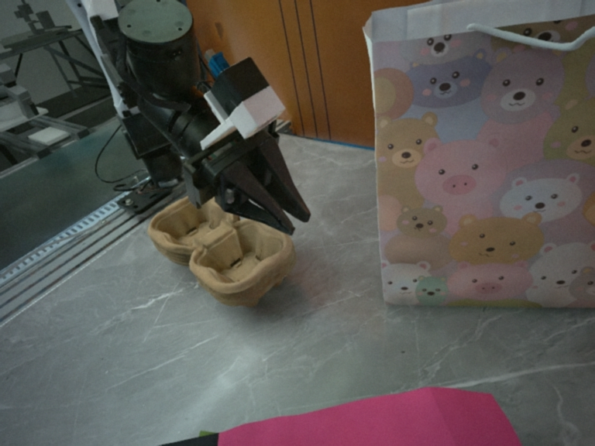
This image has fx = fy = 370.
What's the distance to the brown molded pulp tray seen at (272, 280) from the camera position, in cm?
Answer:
40.8 cm
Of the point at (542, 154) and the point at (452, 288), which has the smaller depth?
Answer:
The point at (542, 154)
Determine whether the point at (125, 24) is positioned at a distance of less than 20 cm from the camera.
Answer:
No
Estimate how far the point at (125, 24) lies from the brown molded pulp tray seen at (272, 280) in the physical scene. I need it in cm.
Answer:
27.1 cm
